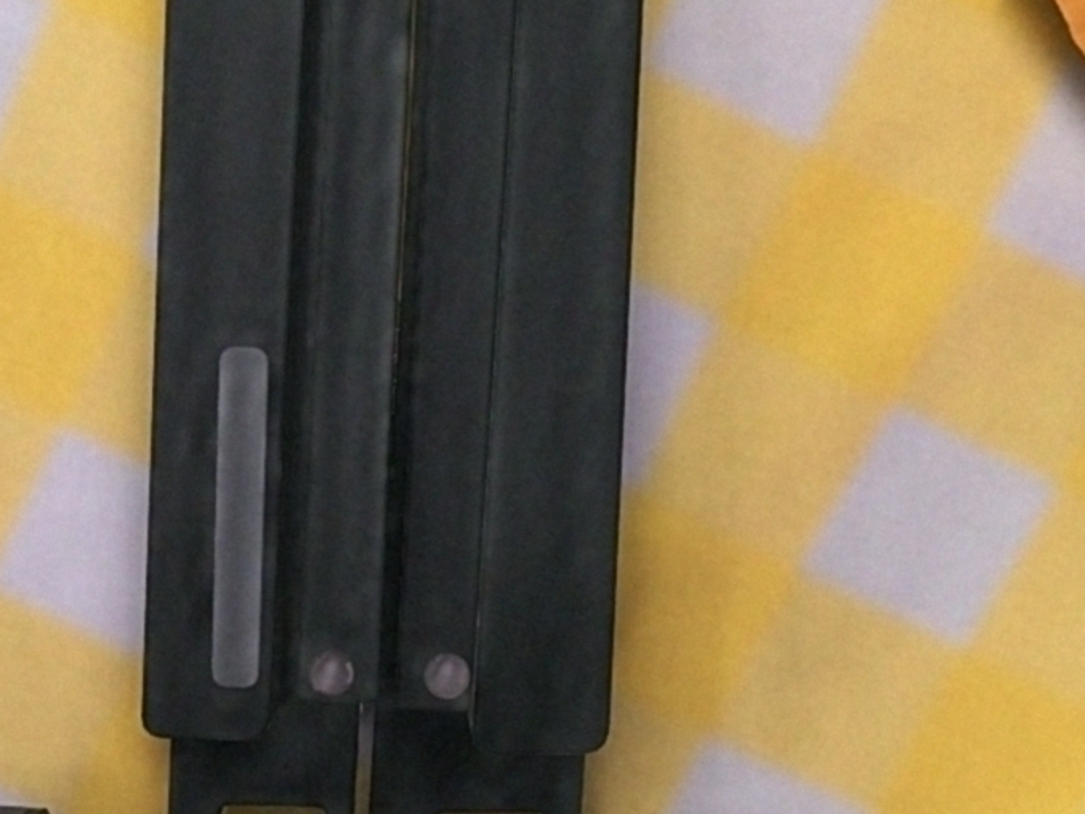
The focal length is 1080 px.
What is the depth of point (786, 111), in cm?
15.6
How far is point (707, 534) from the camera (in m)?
0.16
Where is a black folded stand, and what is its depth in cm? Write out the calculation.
Position in the image: (286, 24)
Edge pixels: (150, 463), (621, 481)
Size in the image = √((621 - 150)² + (481 - 463)²) = 471 px
True size ≈ 6.3 cm
Distance = focal length · true size / size in the image = 1080 · 6.3 / 471 = 14.4 cm
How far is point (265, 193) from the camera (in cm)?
14.1
